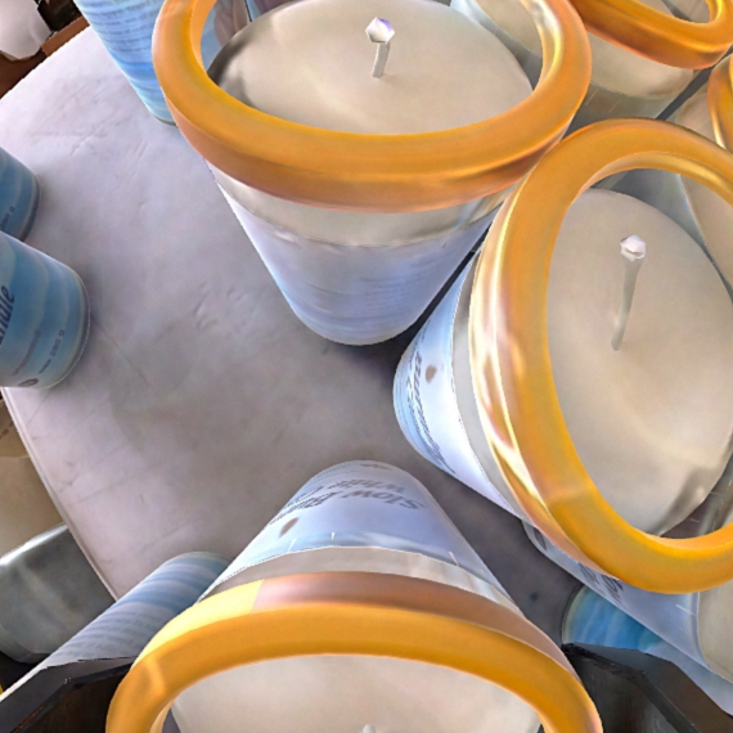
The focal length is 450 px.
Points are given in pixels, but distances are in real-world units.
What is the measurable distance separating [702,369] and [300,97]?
0.097 metres

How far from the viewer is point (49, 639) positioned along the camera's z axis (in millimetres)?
225

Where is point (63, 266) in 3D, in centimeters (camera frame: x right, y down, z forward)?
(-14.6, -4.8, 17.7)

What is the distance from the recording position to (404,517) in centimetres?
8.4

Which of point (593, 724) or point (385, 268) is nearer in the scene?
point (593, 724)

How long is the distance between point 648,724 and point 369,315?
0.115m

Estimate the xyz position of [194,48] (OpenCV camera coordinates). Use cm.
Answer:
(-2.6, -4.7, 5.1)

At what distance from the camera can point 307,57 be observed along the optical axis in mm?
76

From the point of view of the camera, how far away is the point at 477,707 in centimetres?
6.0

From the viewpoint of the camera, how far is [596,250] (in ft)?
0.242

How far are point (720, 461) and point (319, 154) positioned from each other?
9.1cm

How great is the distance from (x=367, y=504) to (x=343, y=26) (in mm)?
104

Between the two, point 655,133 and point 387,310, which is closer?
point 655,133

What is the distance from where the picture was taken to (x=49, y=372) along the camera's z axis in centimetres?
17.0

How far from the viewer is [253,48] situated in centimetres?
7.5

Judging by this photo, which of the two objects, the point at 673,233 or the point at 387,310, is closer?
the point at 673,233

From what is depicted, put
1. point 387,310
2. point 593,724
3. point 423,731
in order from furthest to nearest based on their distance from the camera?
point 387,310, point 423,731, point 593,724

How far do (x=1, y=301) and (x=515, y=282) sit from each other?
6.72 inches

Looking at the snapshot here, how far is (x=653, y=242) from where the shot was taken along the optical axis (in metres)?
0.074

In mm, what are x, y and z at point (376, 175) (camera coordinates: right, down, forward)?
(1, -21, 47)

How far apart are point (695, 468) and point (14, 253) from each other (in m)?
0.224

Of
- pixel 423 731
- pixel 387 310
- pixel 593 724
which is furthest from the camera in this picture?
pixel 387 310

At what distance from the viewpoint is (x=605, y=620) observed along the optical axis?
14.3cm
